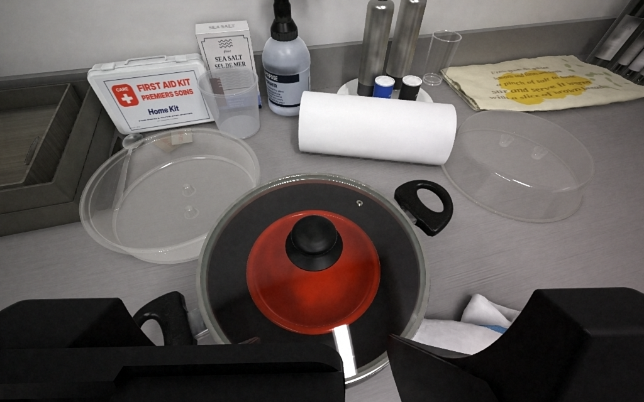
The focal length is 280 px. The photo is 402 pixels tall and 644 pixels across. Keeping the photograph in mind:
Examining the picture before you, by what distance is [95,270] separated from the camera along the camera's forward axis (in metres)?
0.401

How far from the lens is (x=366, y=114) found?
1.630 feet

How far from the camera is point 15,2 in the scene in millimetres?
470

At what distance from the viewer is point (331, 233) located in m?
0.266

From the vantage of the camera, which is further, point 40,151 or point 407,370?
point 40,151

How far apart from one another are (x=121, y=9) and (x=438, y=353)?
71.3cm

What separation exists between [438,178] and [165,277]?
1.607 feet

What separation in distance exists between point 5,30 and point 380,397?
2.737ft

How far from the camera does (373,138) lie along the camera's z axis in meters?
0.503

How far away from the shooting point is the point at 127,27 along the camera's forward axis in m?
0.536

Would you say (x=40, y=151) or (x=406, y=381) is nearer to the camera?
(x=406, y=381)

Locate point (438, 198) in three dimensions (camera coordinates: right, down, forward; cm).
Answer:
(20.8, -0.4, 49.9)

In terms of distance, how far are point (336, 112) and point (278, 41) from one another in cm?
19.4

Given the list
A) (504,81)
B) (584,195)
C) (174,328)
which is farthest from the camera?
(504,81)

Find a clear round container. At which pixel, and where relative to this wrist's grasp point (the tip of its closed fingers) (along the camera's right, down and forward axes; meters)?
(500, 159), offset (0.303, -0.148, 0.325)

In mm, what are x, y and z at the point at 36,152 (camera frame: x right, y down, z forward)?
(-436, -73, 425)

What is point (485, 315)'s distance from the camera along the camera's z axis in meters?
0.342

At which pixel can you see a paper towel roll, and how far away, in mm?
(328, 124), 501 mm

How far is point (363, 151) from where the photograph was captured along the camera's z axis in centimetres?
52.4

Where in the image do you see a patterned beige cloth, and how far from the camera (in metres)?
(480, 93), 0.706 metres

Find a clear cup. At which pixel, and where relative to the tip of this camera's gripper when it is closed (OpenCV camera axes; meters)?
(224, 91), offset (-0.210, -0.310, 0.444)
